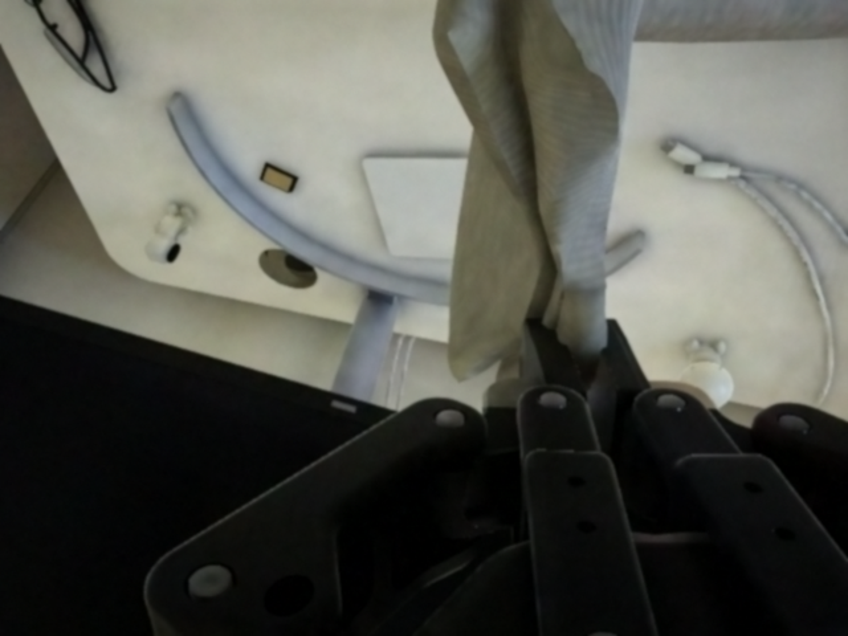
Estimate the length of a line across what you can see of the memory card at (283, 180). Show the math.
Physical size ≈ 3.1 cm
Opposite edges: (262, 170), (295, 186)
Size in the image = √((295 − 262)² + (186 − 170)²) = 37 px
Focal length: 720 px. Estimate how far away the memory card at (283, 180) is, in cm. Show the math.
Depth = focal length × physical size ÷ size in the image = 720 × 3.1 ÷ 37 = 60.3 cm
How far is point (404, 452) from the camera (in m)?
0.11
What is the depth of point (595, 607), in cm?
7.6
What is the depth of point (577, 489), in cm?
9.4
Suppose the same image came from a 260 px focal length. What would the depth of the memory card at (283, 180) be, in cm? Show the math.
Depth = focal length × physical size ÷ size in the image = 260 × 3.1 ÷ 37 = 21.8 cm
